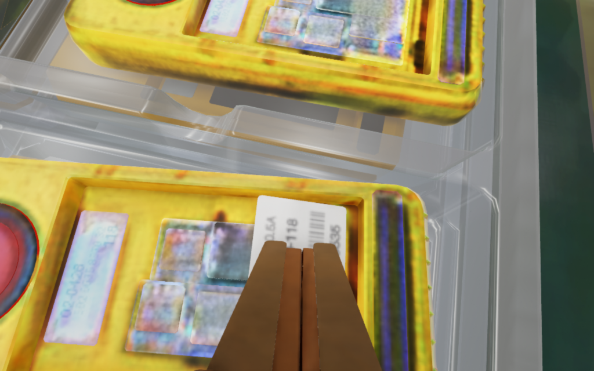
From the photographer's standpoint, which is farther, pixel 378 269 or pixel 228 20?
pixel 228 20

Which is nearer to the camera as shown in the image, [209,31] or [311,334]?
[311,334]

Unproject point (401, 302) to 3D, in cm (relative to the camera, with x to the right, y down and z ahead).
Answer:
(2.5, 2.8, 7.8)

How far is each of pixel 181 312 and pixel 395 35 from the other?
11.0cm

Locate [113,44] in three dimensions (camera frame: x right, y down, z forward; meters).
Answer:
(-0.060, -0.047, 0.108)

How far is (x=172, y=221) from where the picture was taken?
0.301ft

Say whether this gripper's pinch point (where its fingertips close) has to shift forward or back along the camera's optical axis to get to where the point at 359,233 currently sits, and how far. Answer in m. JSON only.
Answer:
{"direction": "forward", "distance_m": 0.023}

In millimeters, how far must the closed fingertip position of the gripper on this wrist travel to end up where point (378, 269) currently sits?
24

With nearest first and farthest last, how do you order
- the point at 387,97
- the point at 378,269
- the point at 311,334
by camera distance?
the point at 311,334, the point at 378,269, the point at 387,97

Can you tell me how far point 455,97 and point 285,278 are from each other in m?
0.081

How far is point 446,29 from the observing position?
0.106m

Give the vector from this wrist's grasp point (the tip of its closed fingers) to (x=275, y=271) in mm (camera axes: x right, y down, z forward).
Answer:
(-4, -4, -12)

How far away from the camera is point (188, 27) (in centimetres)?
11.0

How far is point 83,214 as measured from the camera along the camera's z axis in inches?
3.63

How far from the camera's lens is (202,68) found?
11.0 centimetres

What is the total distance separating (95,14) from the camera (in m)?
0.107

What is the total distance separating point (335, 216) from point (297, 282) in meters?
0.037

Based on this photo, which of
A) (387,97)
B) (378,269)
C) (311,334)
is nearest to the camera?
(311,334)

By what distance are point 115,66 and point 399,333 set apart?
0.126 m

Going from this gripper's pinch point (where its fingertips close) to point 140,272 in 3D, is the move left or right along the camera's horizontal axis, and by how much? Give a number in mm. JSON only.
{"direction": "left", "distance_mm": 42}

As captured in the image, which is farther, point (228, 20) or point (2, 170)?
point (228, 20)

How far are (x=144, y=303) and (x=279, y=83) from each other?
0.076 m

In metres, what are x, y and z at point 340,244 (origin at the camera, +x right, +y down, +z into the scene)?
(0.011, 0.015, 0.085)

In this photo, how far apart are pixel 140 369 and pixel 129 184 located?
4.7 centimetres

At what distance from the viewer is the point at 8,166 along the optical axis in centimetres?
8.9

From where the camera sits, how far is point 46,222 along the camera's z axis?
0.084m

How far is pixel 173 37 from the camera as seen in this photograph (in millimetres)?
104
